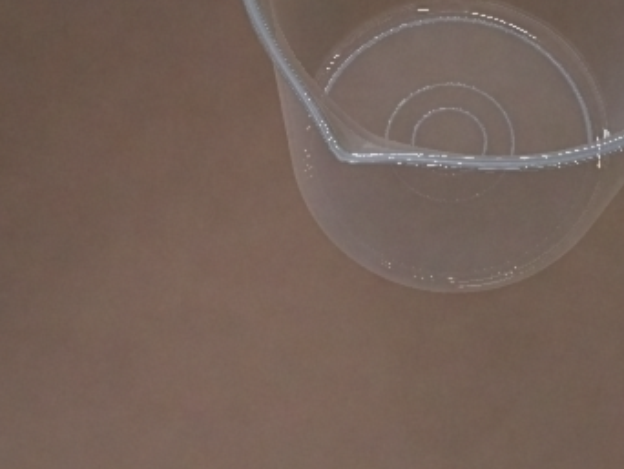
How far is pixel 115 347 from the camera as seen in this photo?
0.23 metres

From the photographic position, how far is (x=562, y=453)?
0.733 ft

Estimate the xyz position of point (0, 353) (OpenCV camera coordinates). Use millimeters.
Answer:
(-71, 27, 234)

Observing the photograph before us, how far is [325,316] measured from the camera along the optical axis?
23.3 cm

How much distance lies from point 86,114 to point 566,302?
0.12 meters

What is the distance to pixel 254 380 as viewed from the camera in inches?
9.05

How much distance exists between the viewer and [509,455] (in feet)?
0.73

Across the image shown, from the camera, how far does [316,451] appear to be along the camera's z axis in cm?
22.5

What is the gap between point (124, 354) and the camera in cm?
23.3

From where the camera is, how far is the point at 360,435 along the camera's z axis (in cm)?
22.6

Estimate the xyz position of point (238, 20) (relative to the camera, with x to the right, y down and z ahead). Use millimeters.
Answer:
(-18, -52, 253)

